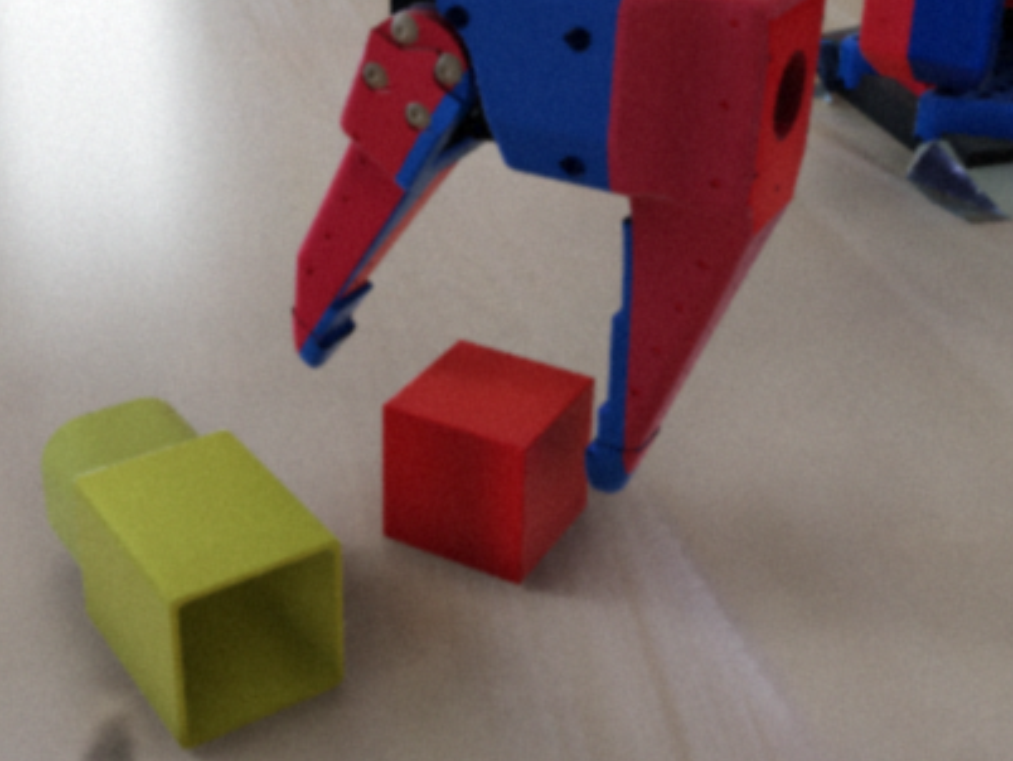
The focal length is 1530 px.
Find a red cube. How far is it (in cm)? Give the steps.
Location: (500, 411)
Edges: (454, 561), (513, 355)
Span in pixels = √((513 - 454)² + (561 - 355)²) = 214 px
True span ≈ 4.2 cm
Distance from the camera = focal length × true span / span in pixels = 1530 × 4.2 / 214 = 30.0 cm
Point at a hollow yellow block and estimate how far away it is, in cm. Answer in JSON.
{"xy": [172, 550], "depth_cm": 24.8}
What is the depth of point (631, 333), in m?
0.264
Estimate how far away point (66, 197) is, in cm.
45.3
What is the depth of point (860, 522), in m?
0.309
